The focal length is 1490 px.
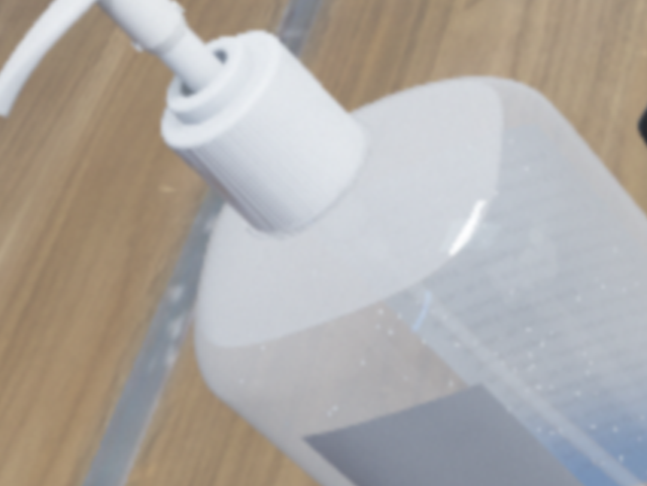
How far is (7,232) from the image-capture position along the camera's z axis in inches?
25.60

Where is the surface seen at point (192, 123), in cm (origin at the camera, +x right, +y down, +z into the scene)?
(-2.6, -2.4, 29.2)

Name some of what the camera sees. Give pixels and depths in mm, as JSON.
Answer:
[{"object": "large plastic dispenser", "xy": [511, 448], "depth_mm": 314}]

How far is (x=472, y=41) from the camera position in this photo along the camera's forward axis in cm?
64.0

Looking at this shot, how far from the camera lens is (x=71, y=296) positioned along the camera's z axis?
2.001 ft

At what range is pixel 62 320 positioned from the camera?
602 mm

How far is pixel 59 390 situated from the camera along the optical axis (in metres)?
0.576

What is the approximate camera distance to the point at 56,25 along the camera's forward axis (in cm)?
27.5

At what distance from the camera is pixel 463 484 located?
32.6 centimetres

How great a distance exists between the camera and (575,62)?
611 mm
